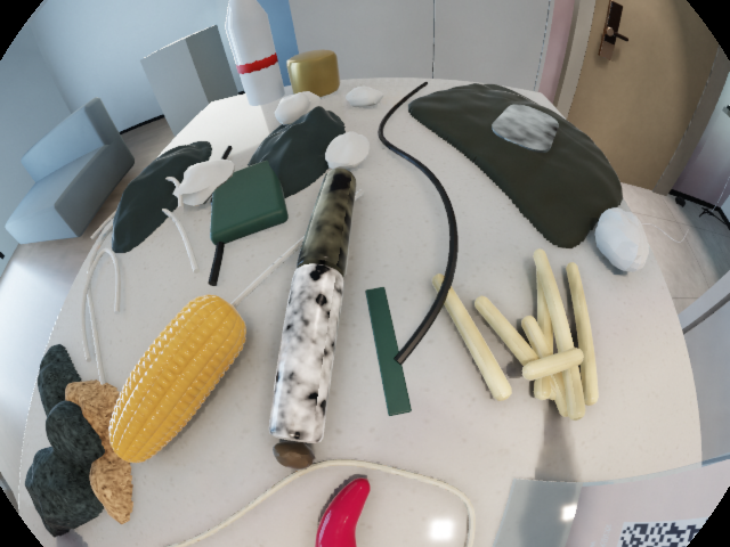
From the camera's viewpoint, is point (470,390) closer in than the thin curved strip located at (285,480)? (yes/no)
No.

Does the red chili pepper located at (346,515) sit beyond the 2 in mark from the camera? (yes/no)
Yes.

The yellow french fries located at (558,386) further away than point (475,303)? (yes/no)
No.

